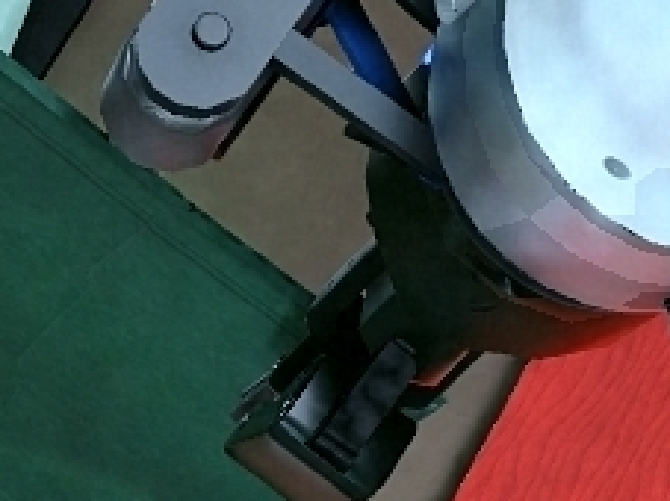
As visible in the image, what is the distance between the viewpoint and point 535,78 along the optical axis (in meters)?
1.313

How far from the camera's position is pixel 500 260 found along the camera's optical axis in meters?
1.374

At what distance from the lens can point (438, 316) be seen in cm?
141.6

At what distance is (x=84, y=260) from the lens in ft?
5.230

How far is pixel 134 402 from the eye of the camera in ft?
5.399

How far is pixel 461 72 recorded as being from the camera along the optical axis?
1346mm

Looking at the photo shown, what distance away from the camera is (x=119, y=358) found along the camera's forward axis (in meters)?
1.629

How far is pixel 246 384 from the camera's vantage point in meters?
1.601

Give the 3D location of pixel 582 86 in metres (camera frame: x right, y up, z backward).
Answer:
(0.049, 0.032, -1.300)

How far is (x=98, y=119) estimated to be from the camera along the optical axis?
220.4cm
